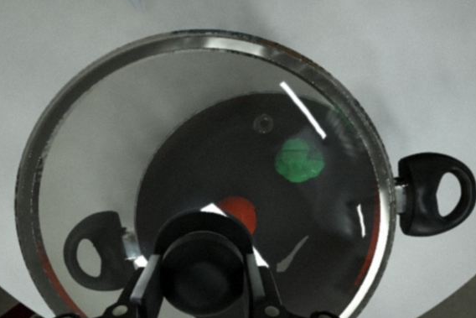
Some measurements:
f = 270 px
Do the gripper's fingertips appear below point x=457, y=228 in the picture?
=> yes
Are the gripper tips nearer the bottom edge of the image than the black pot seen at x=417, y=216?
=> yes
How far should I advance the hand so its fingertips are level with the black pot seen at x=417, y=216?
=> 10.1 centimeters
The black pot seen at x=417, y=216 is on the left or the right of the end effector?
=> right
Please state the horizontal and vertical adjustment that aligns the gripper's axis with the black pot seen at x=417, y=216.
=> right by 19.4 centimeters and down by 1.1 centimeters
